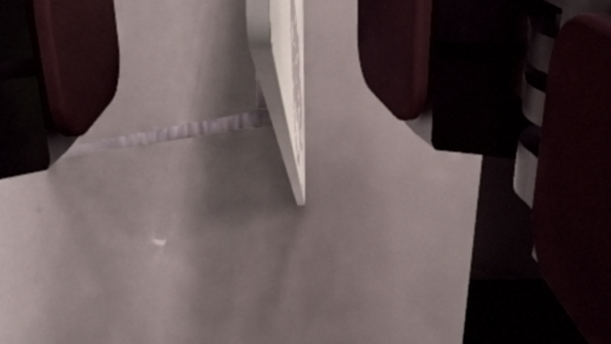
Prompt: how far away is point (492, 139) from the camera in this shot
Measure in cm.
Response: Along the camera's viewing axis, point (492, 139) is 11.6cm out.

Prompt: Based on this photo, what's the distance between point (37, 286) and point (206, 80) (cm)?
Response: The distance separating point (37, 286) and point (206, 80) is roughly 14.0cm.

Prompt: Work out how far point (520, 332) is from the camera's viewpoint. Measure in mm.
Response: From where the picture was taken, point (520, 332) is about 728mm away.

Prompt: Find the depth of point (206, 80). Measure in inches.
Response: In camera coordinates, point (206, 80) has a depth of 16.5in.

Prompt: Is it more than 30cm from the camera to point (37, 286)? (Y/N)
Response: Y

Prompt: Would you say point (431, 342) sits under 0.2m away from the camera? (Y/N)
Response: N

